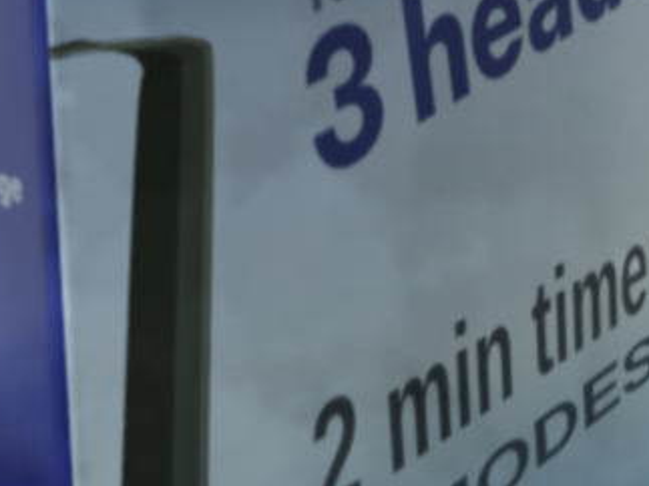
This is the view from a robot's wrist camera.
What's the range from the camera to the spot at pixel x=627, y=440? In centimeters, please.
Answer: I'd estimate 14.6 cm.
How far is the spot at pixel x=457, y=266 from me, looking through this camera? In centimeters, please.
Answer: 12.1 cm.
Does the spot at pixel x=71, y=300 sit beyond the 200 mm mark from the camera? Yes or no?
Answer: No
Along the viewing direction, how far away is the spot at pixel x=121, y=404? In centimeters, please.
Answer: The depth is 9.5 cm.
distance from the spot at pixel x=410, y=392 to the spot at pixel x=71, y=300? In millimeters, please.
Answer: Roughly 34 mm.
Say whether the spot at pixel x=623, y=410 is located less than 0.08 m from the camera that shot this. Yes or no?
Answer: No
